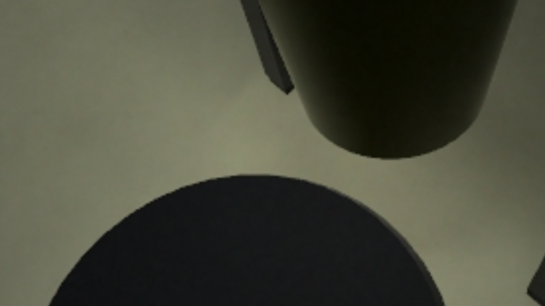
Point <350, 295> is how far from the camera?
560 mm
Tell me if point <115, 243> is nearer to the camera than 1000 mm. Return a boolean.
true
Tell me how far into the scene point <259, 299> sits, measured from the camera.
574 mm
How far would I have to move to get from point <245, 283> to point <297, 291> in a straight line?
49 mm
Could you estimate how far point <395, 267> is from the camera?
565 mm
